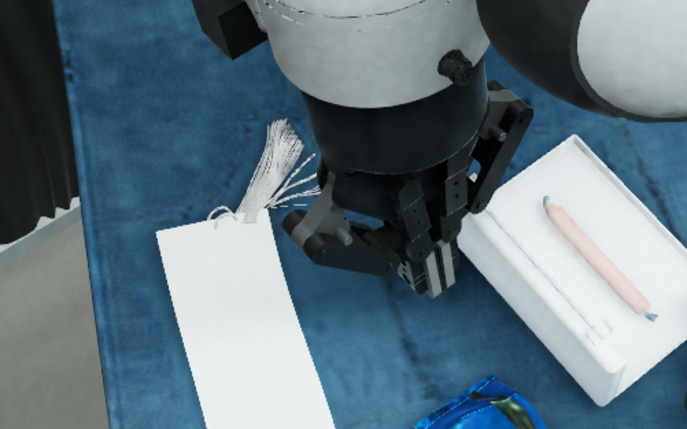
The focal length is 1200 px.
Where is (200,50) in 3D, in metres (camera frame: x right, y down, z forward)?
(-0.091, -0.105, 0.776)

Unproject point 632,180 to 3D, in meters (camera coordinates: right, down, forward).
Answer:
(0.178, -0.021, 0.734)

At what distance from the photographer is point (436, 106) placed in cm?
45.5

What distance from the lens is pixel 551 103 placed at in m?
0.76

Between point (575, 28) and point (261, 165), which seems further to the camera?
point (261, 165)

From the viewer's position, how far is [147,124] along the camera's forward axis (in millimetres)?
753

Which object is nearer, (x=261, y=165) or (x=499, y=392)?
(x=499, y=392)

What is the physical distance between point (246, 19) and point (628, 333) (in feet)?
1.04

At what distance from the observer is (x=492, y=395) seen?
658 mm

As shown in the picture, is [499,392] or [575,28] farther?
[499,392]

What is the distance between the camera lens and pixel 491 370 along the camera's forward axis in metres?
0.68

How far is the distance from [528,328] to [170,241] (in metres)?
0.21

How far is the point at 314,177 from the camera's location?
0.74 m

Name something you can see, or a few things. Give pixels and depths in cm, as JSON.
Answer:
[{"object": "white bookmark", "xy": [266, 392], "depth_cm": 67.8}, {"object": "small pink stick", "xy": [551, 214], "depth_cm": 71.1}]

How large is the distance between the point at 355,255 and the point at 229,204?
21.5 centimetres

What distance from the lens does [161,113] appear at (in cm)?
75.7

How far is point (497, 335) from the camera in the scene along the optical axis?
0.69 meters

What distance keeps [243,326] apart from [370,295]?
0.08 meters
